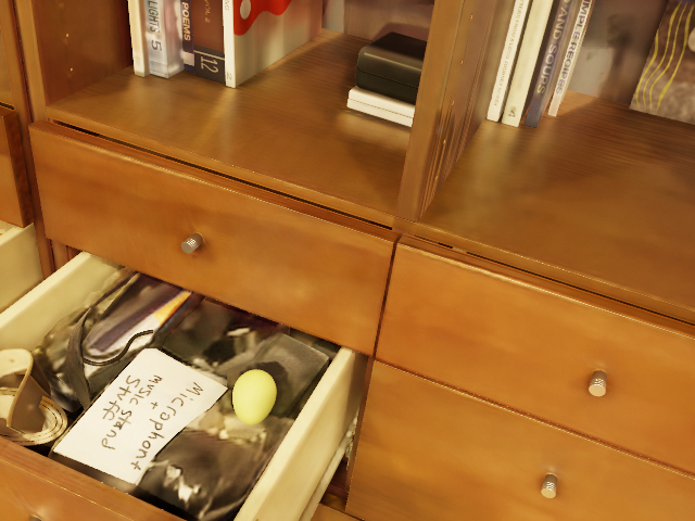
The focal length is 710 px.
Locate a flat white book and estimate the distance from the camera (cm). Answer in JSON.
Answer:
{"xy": [392, 106], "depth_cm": 68.7}

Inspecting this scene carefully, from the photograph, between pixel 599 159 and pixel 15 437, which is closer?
pixel 15 437

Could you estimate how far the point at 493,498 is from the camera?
0.652 m

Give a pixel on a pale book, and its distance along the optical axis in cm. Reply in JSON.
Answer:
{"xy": [164, 46], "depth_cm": 69.8}

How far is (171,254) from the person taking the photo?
648 mm

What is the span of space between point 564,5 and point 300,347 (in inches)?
16.08

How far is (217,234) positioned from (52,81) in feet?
0.680

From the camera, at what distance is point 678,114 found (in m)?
0.779

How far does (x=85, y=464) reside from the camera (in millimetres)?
544

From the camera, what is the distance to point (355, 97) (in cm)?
69.9

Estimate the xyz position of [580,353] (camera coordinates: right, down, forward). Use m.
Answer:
(0.176, 0.070, 0.535)

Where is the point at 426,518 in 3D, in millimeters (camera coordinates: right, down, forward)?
(78, 256, 704)

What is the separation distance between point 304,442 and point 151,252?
8.95 inches

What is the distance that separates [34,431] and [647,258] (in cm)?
50.7

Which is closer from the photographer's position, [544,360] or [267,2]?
[544,360]

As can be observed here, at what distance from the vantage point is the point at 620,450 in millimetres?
568

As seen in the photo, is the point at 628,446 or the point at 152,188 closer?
the point at 628,446

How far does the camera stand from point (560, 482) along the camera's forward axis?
24.01 inches

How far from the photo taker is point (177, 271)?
657 mm
